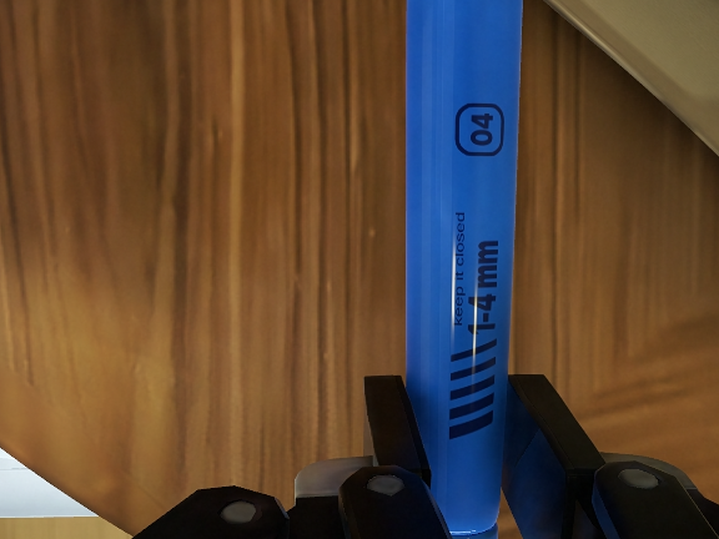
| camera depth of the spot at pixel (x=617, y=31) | 23.5 centimetres |
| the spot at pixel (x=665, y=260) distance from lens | 27.2 centimetres |
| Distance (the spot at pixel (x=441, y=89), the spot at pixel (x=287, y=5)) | 12.0 centimetres |
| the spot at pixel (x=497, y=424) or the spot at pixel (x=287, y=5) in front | the spot at pixel (x=497, y=424) |
